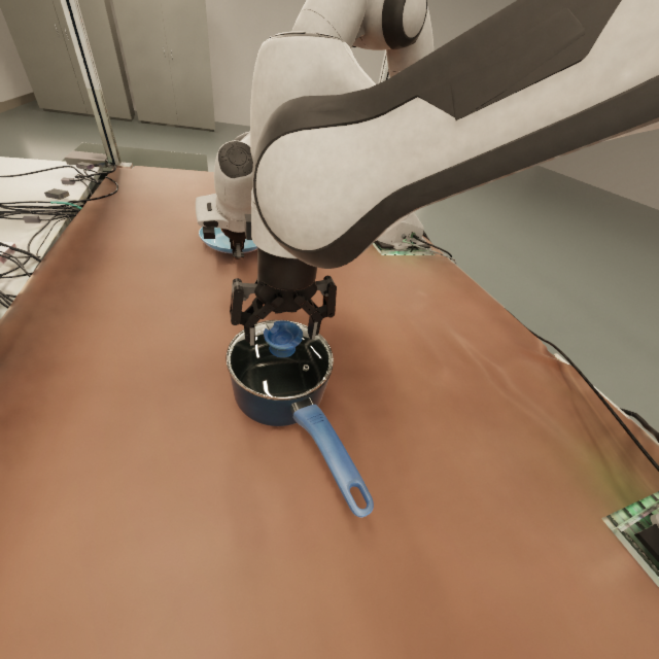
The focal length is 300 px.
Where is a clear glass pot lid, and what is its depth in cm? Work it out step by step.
Pixel: (306, 366)
Edge pixels: (225, 359), (333, 359)
Apparent size = 333 - 225 = 108 px
Physical size ≈ 17.2 cm
Distance from the camera = focal length × physical size / apparent size = 300 × 17.2 / 108 = 47.8 cm
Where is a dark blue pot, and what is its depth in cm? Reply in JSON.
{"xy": [259, 408], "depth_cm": 44.6}
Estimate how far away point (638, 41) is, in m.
0.103
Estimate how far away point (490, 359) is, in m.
0.705
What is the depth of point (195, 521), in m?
0.375
